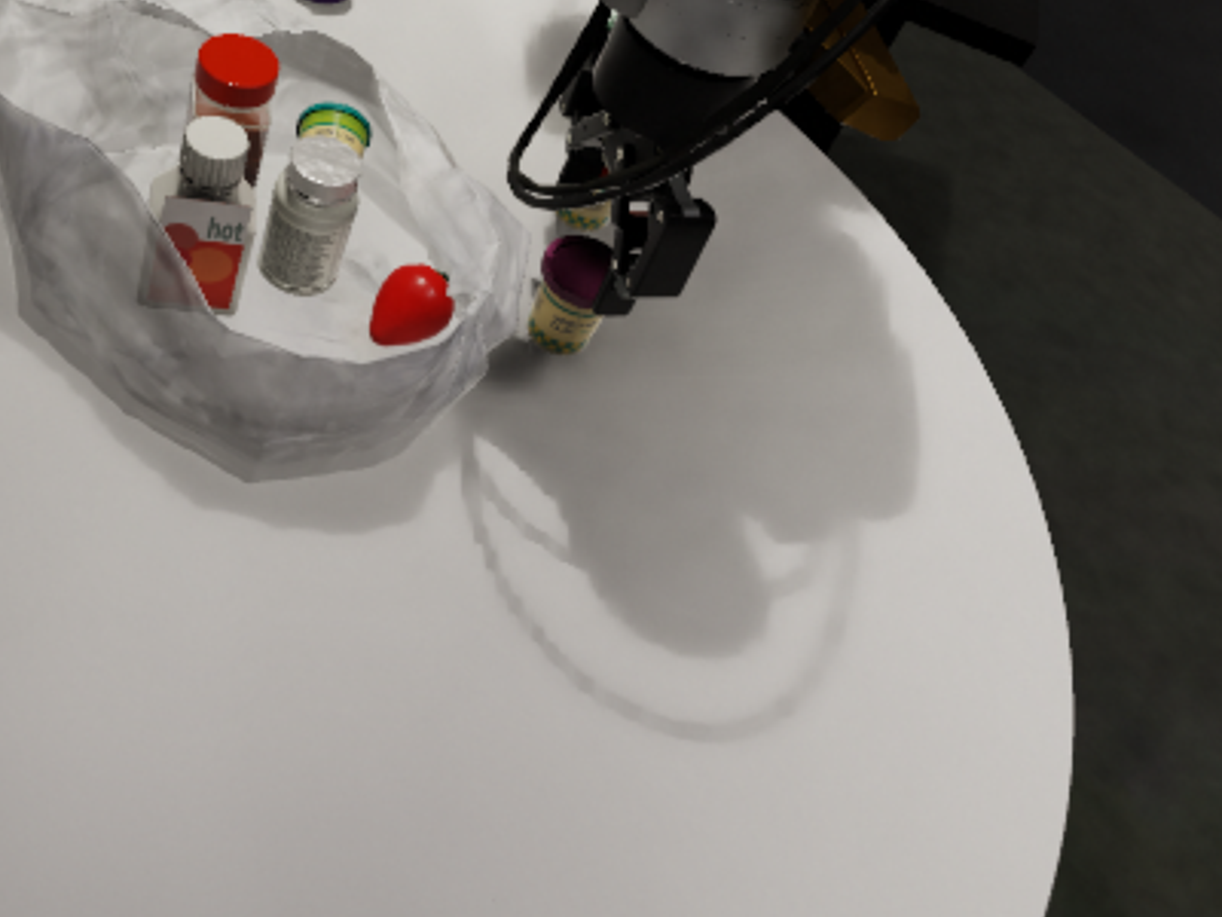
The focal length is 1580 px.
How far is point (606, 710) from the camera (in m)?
0.775
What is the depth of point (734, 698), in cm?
79.9
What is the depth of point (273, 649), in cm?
75.0
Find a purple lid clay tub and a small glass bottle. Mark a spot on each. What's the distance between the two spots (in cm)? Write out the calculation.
Purple lid clay tub: pixel (548, 313), depth ≈ 89.3 cm
Small glass bottle: pixel (310, 261), depth ≈ 86.5 cm
Difference across the image ≈ 13.5 cm
Depth difference = 89.3 - 86.5 = 2.8 cm
Total distance = √(difference across the image² + depth difference²) = √(13.5² + 2.8²) = 13.8 cm
